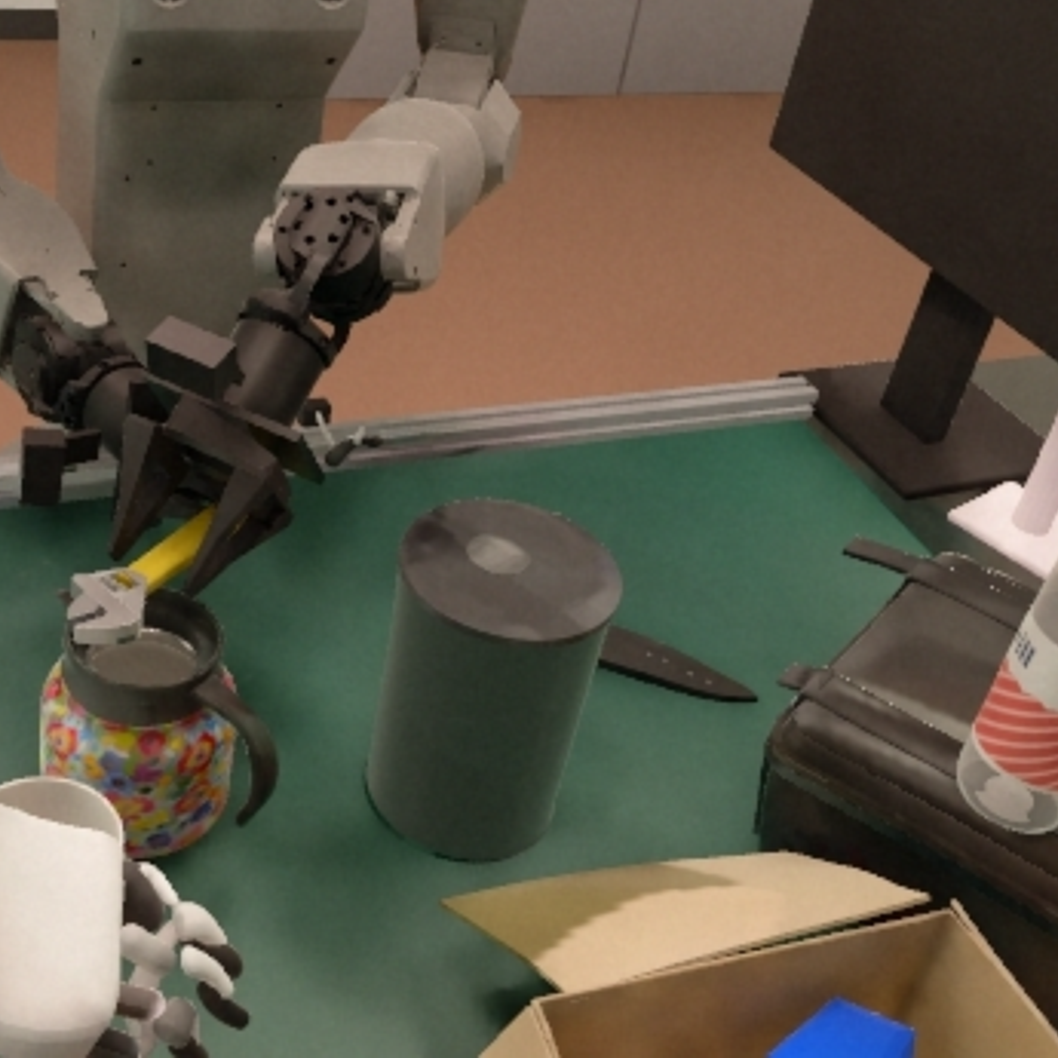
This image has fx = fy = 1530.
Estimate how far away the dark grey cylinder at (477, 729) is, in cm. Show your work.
Physical size ~ 11.9 cm
Endpoints: (377, 706), (569, 751)
Size in the image = sqrt((569 - 377)**2 + (751 - 706)**2) = 197 px
Depth = focal length * physical size / size in the image = 1530 * 11.9 / 197 = 92.4 cm
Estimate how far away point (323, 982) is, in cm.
85.2
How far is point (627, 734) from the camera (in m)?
1.051
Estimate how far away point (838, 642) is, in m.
1.166
